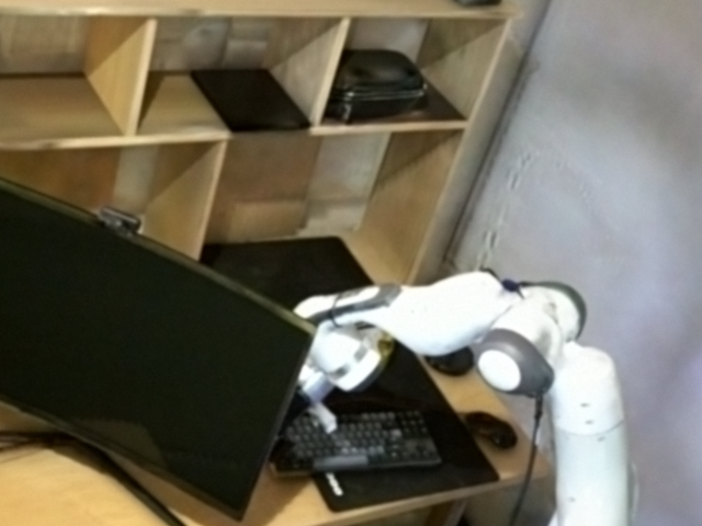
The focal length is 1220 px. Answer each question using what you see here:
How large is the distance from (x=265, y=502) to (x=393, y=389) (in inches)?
18.40

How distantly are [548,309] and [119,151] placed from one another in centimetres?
110.1

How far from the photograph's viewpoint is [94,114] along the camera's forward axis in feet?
7.455

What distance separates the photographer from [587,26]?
9.316 feet

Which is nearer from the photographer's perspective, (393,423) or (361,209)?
(393,423)

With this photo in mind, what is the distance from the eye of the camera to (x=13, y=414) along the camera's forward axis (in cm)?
228.5

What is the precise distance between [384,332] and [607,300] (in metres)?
0.593

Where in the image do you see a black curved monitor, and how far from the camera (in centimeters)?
[205, 353], 197.1 centimeters

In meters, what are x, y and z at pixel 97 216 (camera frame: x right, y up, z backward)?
(-0.402, 0.074, -1.931)

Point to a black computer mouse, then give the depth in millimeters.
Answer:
(497, 432), 2581 millimeters

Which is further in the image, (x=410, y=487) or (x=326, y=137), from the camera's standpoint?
(x=326, y=137)

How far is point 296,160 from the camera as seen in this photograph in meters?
2.818

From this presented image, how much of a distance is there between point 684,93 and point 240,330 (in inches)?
47.66

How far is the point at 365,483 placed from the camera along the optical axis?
7.860 ft

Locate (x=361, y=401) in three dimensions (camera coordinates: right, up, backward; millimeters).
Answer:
(22, -293, -2582)

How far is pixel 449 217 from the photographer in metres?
3.290

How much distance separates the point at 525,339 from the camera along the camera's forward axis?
178.5 centimetres

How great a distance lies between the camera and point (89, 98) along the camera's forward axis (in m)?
2.314

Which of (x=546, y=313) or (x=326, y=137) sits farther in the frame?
(x=326, y=137)
